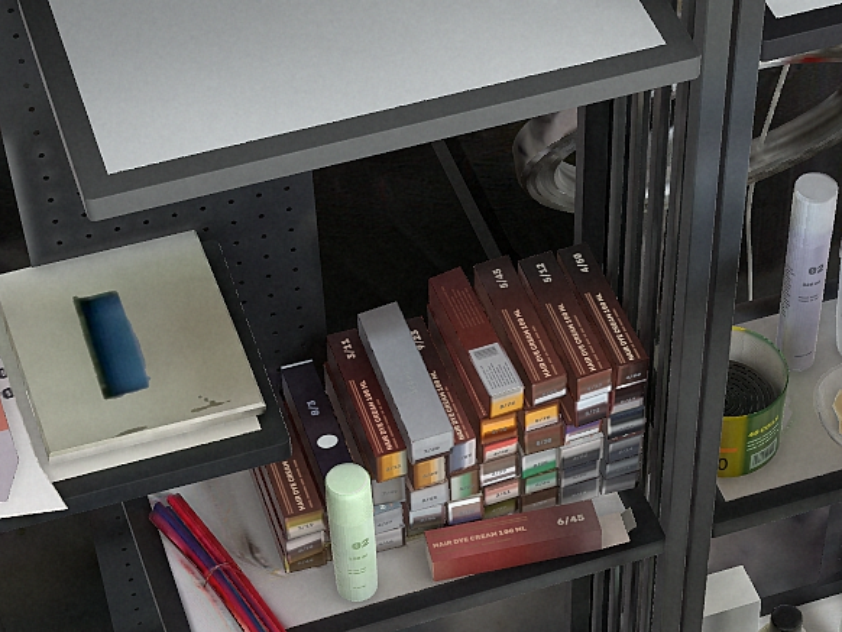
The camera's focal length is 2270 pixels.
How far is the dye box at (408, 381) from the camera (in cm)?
250.2
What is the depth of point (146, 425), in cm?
215.0
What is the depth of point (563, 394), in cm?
238.4
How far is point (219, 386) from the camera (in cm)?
218.1
